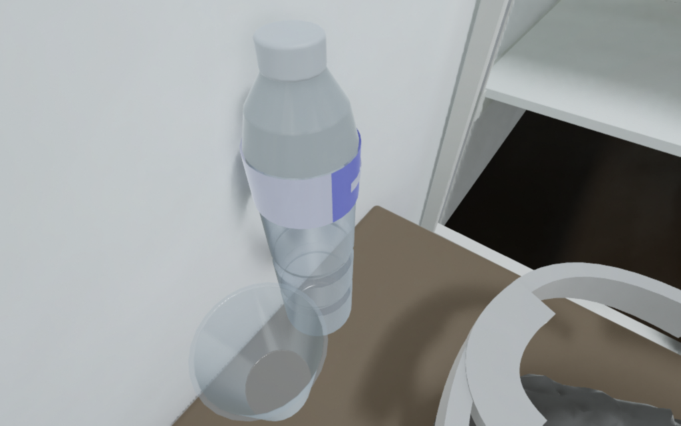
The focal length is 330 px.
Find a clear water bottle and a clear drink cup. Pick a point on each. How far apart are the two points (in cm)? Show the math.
Clear water bottle: at (303, 154), depth ≈ 15.7 cm
Clear drink cup: at (245, 351), depth ≈ 27.8 cm
Difference across the image ≈ 15.6 cm
Depth difference = 27.8 - 15.7 = 12.1 cm
Straight-line distance = sqrt(difference across the image^2 + depth difference^2) = sqrt(15.6^2 + 12.1^2) = 19.7 cm
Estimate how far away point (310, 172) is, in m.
0.162
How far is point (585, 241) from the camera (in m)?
0.992
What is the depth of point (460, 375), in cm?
19.1
